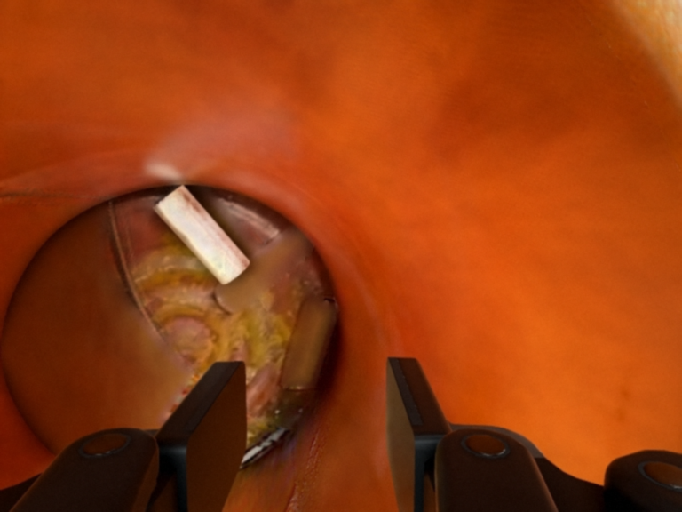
The short tube at (x=193, y=235) lies at roughly 9.8 inches from the camera.
The distance separating the short tube at (x=193, y=235) and the spot at (x=385, y=40) is roughly 7.4 inches.
The distance from the camera to the spot at (x=500, y=337) exceeds that to the spot at (x=596, y=313) by 1.6 inches.
The offset in depth of the spot at (x=229, y=440) relative to the spot at (x=175, y=452) is 0.9 inches.
